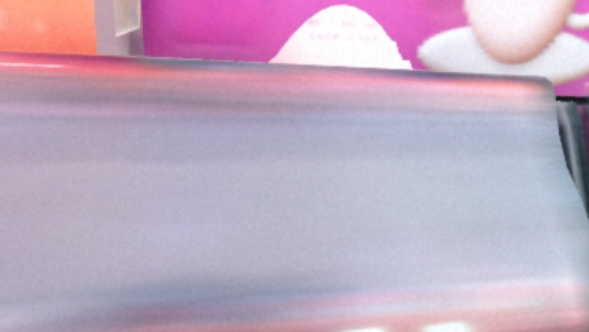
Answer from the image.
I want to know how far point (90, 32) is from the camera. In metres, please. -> Estimated at 0.076 metres.
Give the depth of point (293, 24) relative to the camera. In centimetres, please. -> It's about 11.1 centimetres away.
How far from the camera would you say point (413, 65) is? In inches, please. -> That's 4.6 inches.
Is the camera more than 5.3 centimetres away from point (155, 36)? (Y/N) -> Y.
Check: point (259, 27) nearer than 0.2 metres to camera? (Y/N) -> Y.
